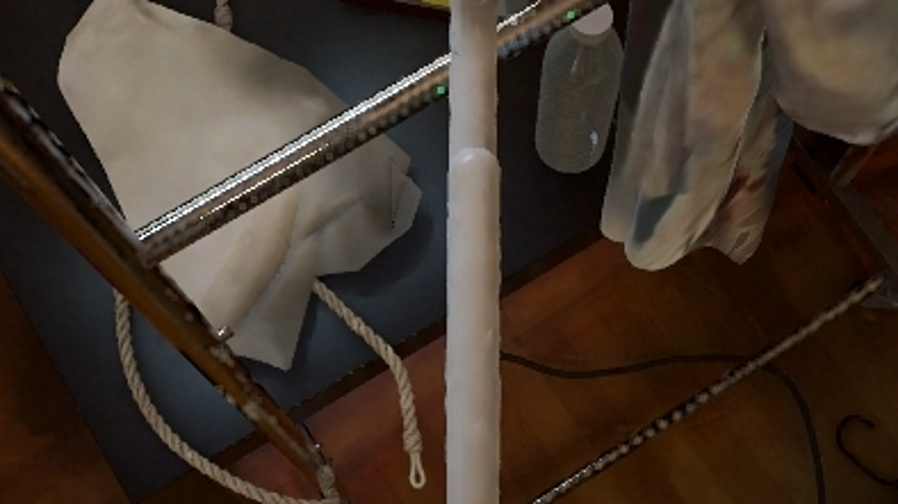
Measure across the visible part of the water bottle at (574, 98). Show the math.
True span ≈ 5.7 cm
Endpoints: (540, 94), (615, 103)
Apparent span = sqrt((615 - 540)^2 + (103 - 94)^2) = 76 px
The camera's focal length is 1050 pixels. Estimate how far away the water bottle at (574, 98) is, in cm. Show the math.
Depth = focal length * true span / apparent span = 1050 * 5.7 / 76 = 78.8 cm
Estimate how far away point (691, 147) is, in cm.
69.7
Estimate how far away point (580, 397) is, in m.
1.335
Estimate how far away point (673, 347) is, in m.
1.346
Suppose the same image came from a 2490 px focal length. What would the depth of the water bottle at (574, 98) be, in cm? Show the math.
Depth = focal length * true span / apparent span = 2490 * 5.7 / 76 = 186.8 cm
